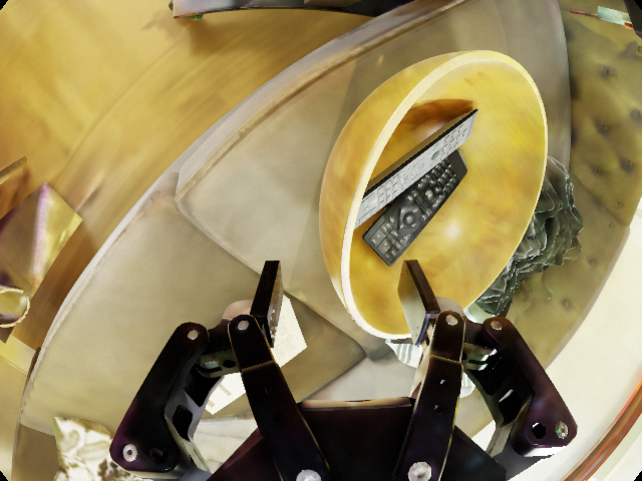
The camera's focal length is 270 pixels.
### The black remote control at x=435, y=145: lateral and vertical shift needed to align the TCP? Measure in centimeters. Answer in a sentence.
Pointing the fingers straight at the black remote control at x=435, y=145 calls for a shift of 10.0cm right and 3.9cm up.

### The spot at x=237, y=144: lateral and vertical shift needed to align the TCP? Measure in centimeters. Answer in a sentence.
Pointing the fingers straight at the spot at x=237, y=144 calls for a shift of 9.2cm left and 3.6cm up.

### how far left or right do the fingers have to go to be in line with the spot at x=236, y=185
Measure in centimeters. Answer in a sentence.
The off-center distance of the spot at x=236, y=185 from the gripper centerline is 9.7cm left.

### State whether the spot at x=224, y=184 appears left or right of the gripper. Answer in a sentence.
Relative to the end effector, the spot at x=224, y=184 falls on the left.

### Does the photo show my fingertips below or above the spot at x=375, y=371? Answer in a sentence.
The fingertips appear above the spot at x=375, y=371 in the photo.

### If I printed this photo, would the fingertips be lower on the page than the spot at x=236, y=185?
Yes.

